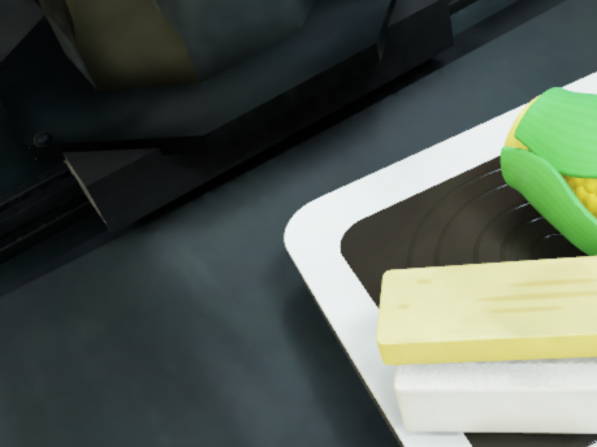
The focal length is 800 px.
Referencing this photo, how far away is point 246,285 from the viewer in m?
0.314

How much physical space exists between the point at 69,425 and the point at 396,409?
5.12 inches

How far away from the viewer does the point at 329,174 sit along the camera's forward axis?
35.3 centimetres

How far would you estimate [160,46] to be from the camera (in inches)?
13.66

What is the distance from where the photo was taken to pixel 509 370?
18.7 centimetres

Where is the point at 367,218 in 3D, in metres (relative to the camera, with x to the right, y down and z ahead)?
(0.024, -0.001, 0.273)

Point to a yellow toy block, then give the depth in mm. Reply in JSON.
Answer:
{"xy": [546, 308], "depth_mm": 185}

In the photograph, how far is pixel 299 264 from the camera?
26.5cm

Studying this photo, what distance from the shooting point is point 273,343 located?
288 mm

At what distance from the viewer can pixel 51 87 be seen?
0.389m

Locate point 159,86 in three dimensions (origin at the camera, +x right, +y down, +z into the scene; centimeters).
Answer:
(-6.1, -6.1, 36.2)

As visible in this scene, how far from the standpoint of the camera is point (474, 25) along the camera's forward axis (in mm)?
418
